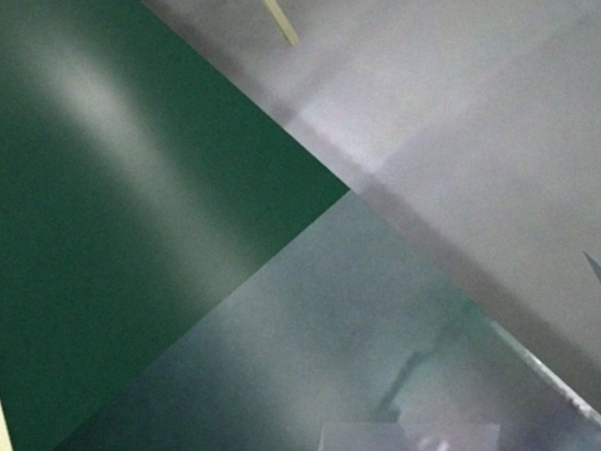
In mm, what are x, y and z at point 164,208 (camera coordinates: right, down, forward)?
(-154, -20, 812)

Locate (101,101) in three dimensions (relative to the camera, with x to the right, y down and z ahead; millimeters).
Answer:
(-283, -176, 1018)

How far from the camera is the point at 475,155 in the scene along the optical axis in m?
1.640

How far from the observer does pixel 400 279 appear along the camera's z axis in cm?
60.9

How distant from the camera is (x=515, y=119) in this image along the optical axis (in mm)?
1646

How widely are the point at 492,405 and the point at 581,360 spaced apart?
2.767ft

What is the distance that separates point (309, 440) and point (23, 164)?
2.168 ft

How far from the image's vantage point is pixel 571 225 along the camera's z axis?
4.685 feet

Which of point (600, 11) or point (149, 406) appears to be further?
point (600, 11)

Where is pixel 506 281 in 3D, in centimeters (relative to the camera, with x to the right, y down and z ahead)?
(40.3, 11.0, 142.3)

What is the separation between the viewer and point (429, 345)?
56.2 centimetres

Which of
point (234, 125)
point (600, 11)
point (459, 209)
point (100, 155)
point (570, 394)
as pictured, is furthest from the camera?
point (600, 11)

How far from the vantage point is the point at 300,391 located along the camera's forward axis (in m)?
0.591

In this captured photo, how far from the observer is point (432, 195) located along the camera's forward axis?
5.350ft

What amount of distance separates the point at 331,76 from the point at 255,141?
4.234 feet

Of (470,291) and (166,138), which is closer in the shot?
(166,138)

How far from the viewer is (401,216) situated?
5.371ft

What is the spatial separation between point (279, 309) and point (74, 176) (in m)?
0.423

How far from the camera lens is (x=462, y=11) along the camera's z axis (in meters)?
1.943

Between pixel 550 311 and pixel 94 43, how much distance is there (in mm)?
933

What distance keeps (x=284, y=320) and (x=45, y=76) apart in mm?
722

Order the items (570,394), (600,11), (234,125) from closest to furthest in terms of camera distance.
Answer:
(570,394) → (234,125) → (600,11)
